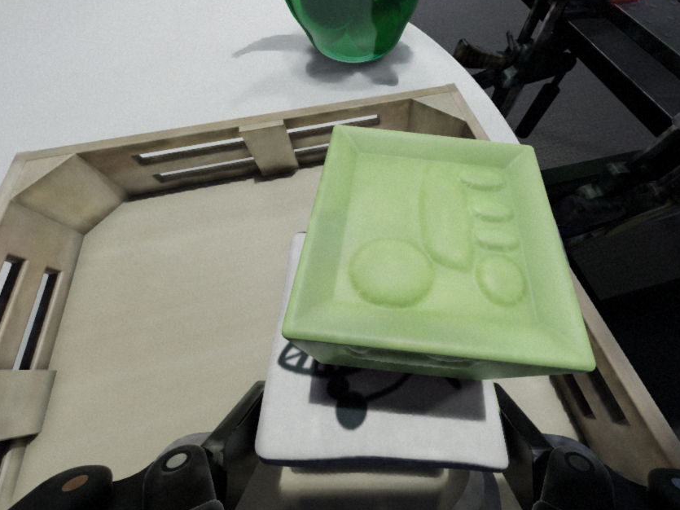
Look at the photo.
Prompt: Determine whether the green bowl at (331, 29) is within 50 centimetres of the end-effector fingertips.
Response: Yes

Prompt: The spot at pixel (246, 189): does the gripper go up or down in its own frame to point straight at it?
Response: Up

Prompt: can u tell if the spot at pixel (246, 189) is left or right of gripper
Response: Left

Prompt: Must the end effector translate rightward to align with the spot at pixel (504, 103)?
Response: Yes

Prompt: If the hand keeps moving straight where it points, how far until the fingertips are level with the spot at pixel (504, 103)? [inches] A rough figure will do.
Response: Around 10 inches

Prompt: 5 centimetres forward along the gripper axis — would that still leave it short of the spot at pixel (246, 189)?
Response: Yes

